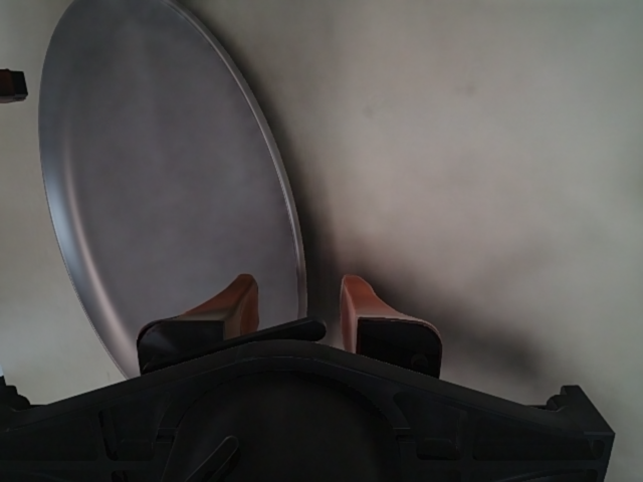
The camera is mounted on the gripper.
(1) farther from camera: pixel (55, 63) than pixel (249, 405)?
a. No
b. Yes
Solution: b
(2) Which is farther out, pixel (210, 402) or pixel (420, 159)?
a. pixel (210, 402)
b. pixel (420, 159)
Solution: b
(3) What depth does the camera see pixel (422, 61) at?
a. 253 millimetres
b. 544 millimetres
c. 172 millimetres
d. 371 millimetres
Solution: c
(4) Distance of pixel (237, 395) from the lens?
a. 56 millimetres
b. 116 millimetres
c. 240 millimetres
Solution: b
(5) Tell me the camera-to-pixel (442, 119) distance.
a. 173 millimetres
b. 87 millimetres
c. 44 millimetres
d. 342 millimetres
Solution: a
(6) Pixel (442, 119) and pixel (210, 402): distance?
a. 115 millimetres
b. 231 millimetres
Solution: a
